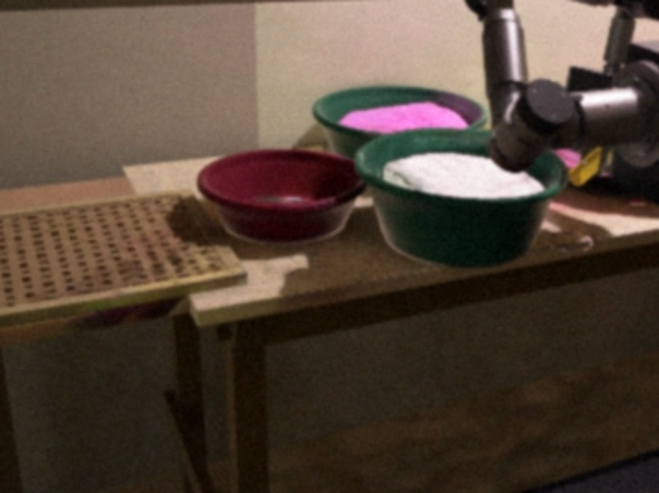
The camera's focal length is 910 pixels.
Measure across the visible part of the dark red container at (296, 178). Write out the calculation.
Real size ≈ 27.7 cm
Edge pixels: (201, 195), (361, 195)
Size in pixels = 361 - 201 = 160 px
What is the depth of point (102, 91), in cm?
187.6
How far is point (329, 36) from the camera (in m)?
2.057
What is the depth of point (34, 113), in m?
1.832
